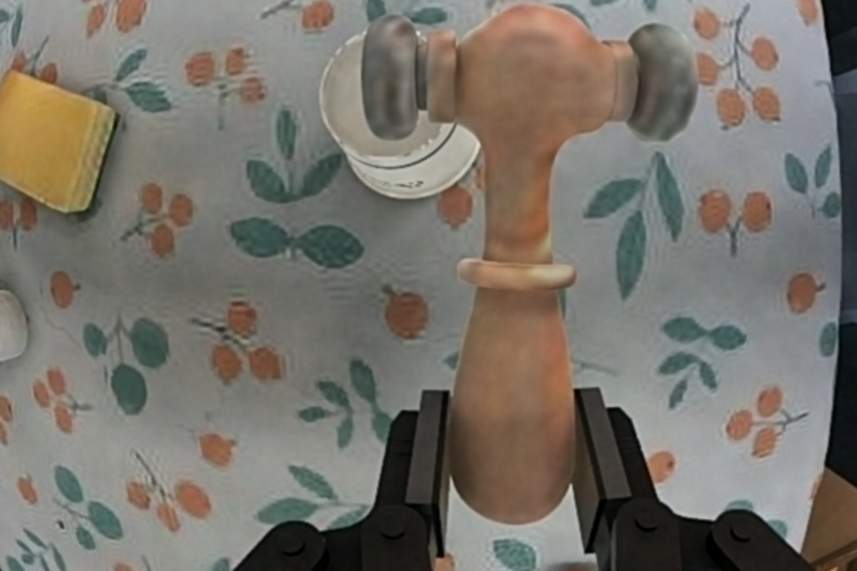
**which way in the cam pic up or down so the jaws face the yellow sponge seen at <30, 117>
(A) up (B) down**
A

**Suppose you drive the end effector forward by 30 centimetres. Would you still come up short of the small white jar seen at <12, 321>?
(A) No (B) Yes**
A

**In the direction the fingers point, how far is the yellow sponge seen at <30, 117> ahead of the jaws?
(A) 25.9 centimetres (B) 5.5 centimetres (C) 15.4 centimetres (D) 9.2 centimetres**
C

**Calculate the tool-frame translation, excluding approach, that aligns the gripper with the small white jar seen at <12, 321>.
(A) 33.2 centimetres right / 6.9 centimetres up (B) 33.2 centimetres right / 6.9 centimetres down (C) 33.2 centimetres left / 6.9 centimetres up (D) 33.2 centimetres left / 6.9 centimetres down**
D

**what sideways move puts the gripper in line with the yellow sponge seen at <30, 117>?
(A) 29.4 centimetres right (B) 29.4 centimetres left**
B

